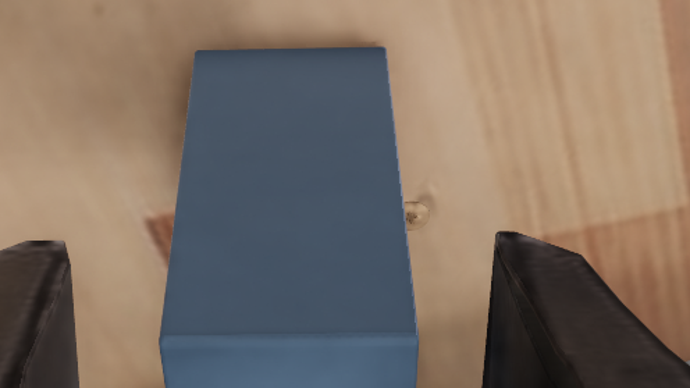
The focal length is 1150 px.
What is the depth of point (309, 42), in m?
0.18
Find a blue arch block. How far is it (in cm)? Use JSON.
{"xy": [323, 358], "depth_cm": 13.2}
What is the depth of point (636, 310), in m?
0.21
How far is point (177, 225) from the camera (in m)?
0.15
